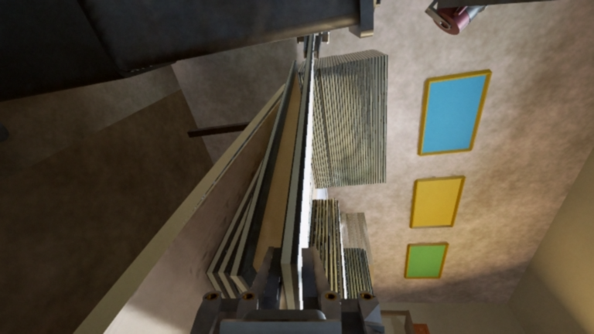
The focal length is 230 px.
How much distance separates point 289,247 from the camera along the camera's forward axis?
143mm

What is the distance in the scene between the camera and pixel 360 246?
1746 millimetres

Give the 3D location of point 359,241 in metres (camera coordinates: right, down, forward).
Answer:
(0.472, 0.566, 1.778)

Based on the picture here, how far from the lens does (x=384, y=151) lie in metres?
1.096

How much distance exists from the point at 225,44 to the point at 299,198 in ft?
0.792

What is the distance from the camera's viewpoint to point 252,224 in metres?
0.235

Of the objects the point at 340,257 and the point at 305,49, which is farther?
the point at 340,257

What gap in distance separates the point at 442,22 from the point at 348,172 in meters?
0.694

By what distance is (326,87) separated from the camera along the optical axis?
3.198 feet

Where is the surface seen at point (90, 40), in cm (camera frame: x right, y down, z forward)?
(-26.8, -16.4, 30.4)

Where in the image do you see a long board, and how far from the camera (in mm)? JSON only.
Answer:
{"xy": [294, 220], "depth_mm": 158}

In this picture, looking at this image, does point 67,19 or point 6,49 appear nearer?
point 67,19

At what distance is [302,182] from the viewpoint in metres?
0.185

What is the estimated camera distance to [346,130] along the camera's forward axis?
3.511 feet

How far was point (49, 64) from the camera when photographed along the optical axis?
32.7 cm

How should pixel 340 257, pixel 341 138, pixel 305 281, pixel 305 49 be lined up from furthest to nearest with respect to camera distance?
pixel 341 138, pixel 340 257, pixel 305 49, pixel 305 281

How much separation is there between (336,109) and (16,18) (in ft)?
2.935

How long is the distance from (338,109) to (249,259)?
0.900 meters
